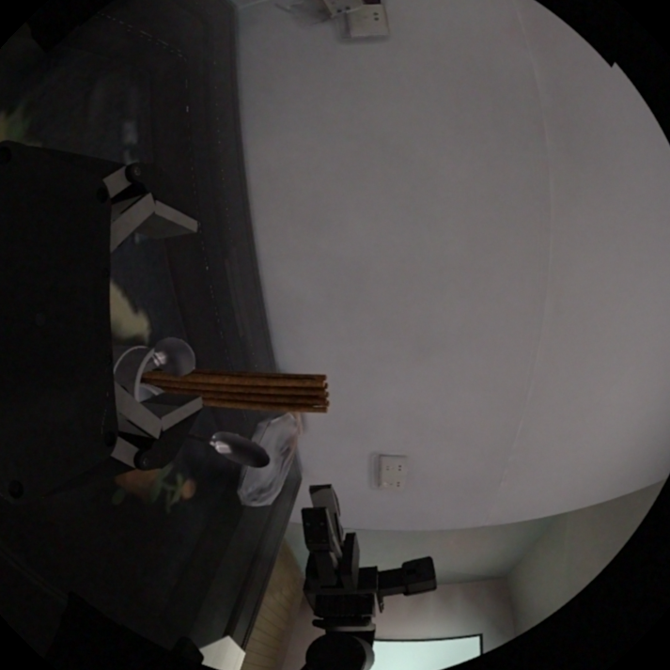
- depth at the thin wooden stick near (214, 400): 23 centimeters.
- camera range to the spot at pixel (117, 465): 8 centimeters.
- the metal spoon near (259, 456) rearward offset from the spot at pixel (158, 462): 13 centimeters.
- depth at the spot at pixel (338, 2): 36 centimeters.
